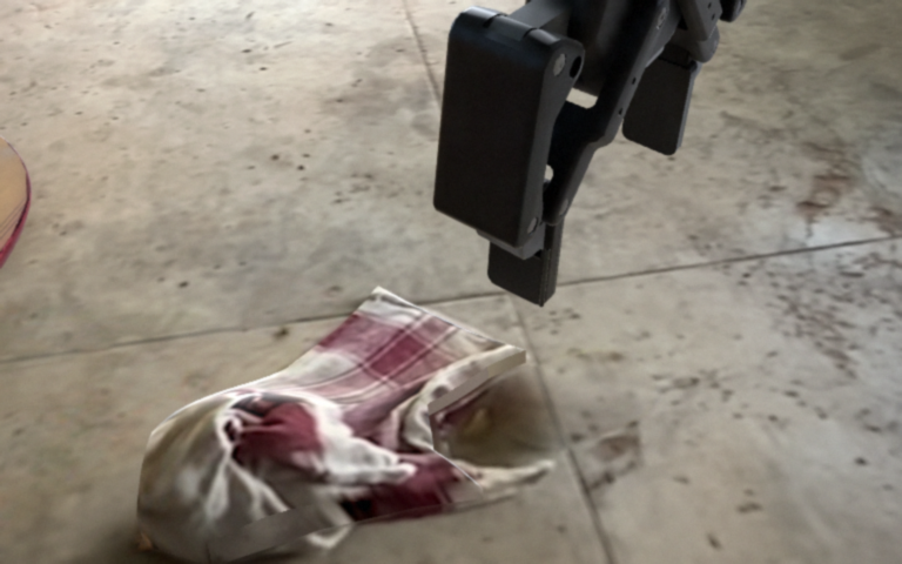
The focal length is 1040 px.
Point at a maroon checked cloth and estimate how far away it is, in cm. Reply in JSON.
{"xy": [195, 502], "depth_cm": 62.1}
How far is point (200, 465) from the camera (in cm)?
63.2
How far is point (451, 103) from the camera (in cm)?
25.9
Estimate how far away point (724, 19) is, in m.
0.355
